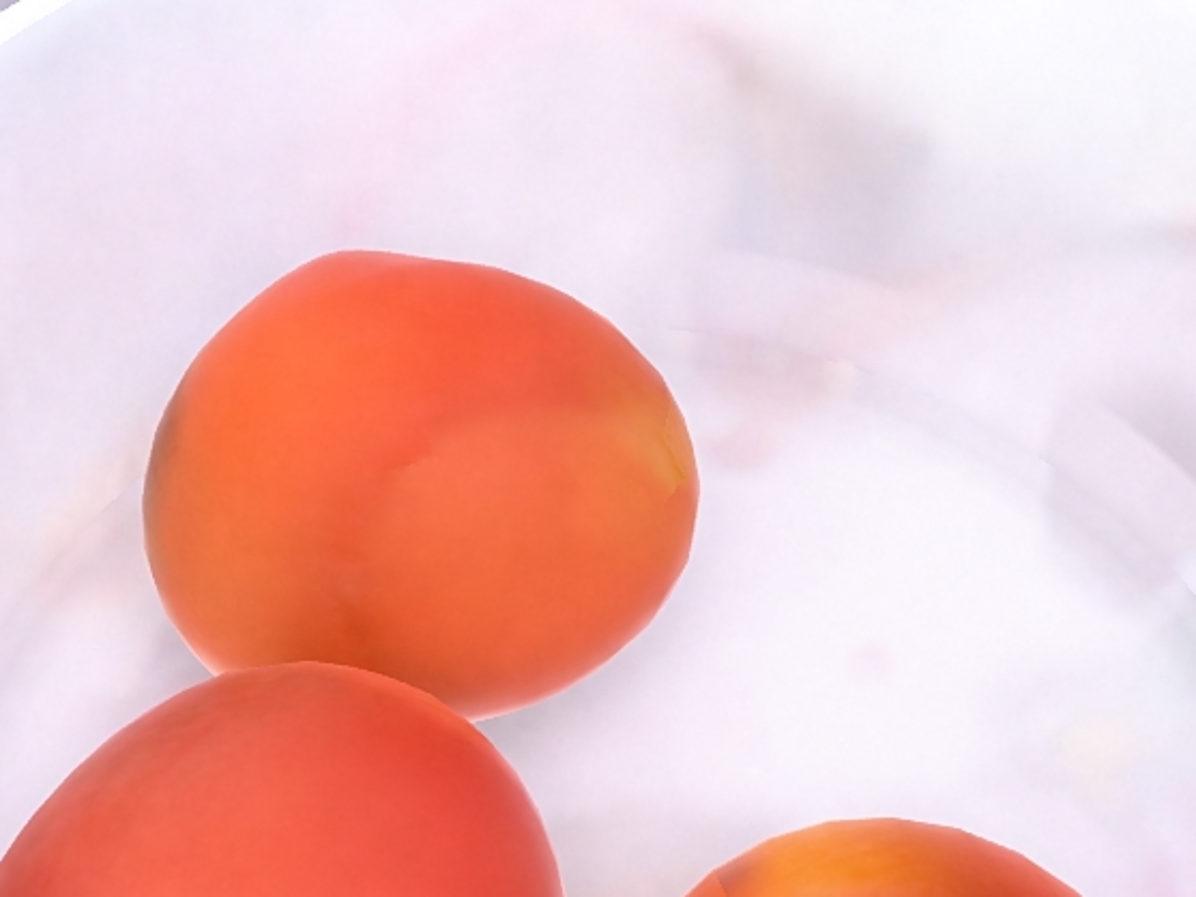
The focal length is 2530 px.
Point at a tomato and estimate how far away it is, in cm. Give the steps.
Pixel: (318, 456)
Edge pixels: (154, 433), (693, 533)
Size in the image = sqrt((693 - 154)**2 + (533 - 433)**2) = 548 px
True size ~ 5.9 cm
Distance from the camera = focal length * true size / size in the image = 2530 * 5.9 / 548 = 27.2 cm
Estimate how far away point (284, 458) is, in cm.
26.1
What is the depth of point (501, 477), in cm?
25.7
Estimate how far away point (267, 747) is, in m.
0.230
